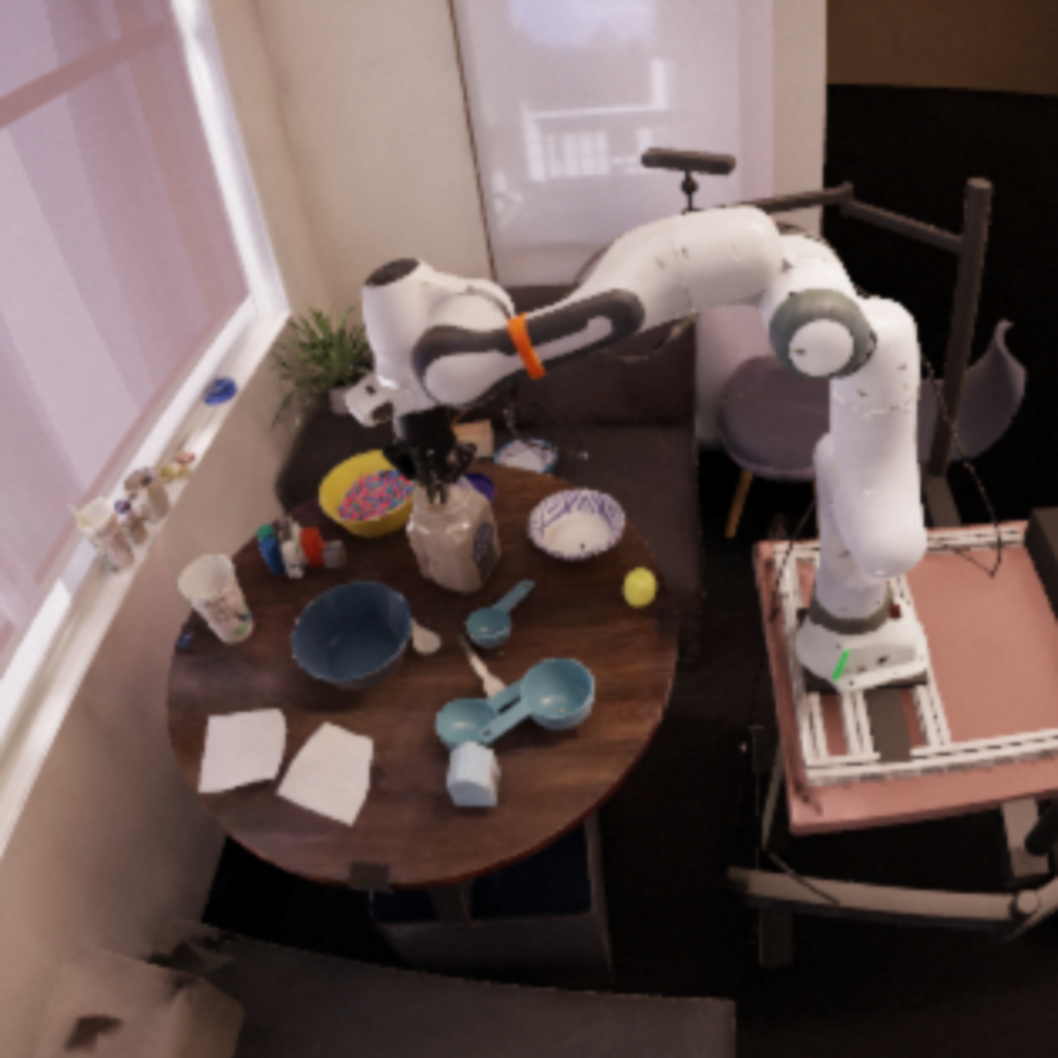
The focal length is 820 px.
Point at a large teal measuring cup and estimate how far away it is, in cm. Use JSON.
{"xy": [549, 680], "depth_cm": 103.9}
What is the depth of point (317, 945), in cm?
170.5
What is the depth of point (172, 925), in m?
1.397
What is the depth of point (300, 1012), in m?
1.241
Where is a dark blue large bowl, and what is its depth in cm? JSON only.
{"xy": [357, 619], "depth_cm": 116.6}
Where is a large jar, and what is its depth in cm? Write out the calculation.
Position in the image: (451, 535)
Edge pixels: (413, 547), (496, 528)
Size in the image = √((496 − 413)² + (547 − 528)²) = 85 px
Real size ≈ 12.6 cm
Distance from the camera = focal length × real size / size in the image = 820 × 12.6 / 85 = 121.6 cm
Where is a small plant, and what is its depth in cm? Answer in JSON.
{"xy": [340, 377], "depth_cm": 234.6}
